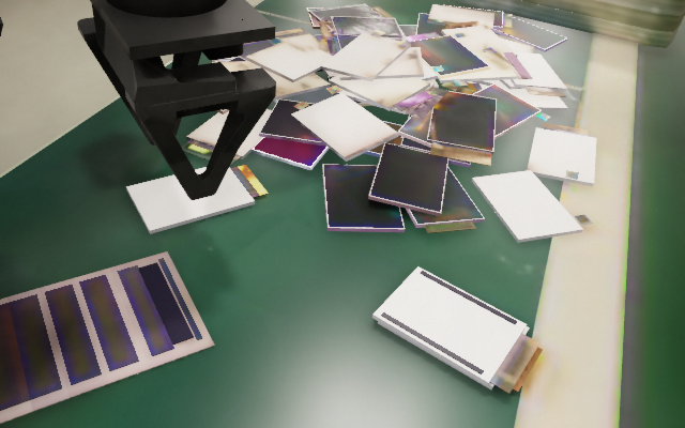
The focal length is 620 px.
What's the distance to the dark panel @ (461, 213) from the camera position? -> The dark panel @ (461, 213) lies at roughly 379 mm from the camera.
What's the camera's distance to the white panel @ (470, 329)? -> In camera coordinates, the white panel @ (470, 329) has a depth of 305 mm.
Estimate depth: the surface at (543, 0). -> Relative to the camera, the surface at (543, 0) sits at a depth of 632 mm.
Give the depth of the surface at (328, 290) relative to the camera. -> The estimated depth of the surface at (328, 290) from the camera is 325 mm.
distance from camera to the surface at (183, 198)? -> The z-distance from the camera to the surface at (183, 198) is 368 mm.
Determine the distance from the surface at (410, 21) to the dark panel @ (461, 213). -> The vector from the surface at (410, 21) to the dark panel @ (461, 213) has a length of 302 mm.
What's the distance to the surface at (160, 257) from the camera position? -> From where the picture was taken, the surface at (160, 257) is about 331 mm away.
